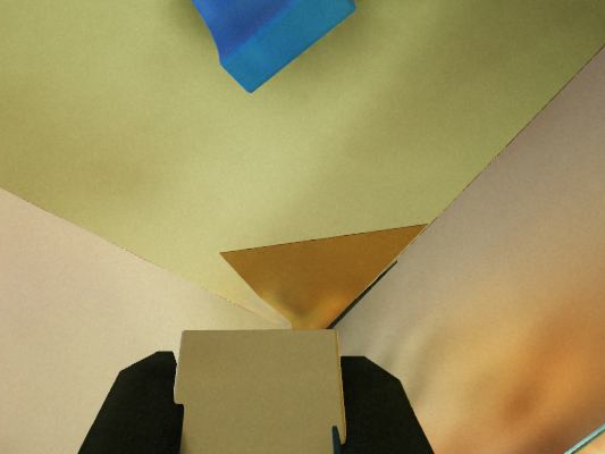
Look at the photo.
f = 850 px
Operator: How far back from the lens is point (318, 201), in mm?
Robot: That's 236 mm.
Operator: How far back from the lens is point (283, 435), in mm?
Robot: That's 136 mm.
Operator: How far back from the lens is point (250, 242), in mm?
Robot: That's 244 mm.
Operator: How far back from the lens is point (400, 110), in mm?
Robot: That's 219 mm.
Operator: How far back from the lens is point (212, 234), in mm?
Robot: That's 242 mm.
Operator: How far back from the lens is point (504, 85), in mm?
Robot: That's 216 mm.
